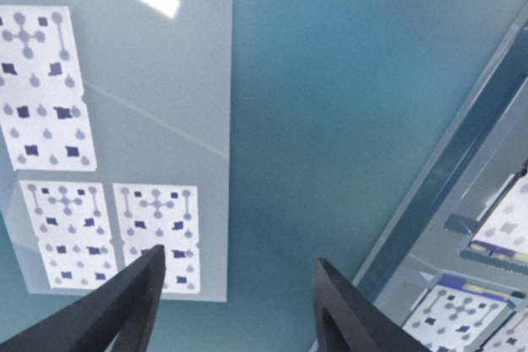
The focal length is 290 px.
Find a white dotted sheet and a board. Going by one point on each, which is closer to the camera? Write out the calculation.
White dotted sheet: pixel (43, 51), depth ≈ 12.7 cm
Board: pixel (486, 247), depth ≈ 14.8 cm
Comparison: 12.7 < 14.8
Answer: white dotted sheet
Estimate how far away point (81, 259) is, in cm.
17.2
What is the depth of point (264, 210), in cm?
15.9
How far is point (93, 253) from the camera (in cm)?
17.0
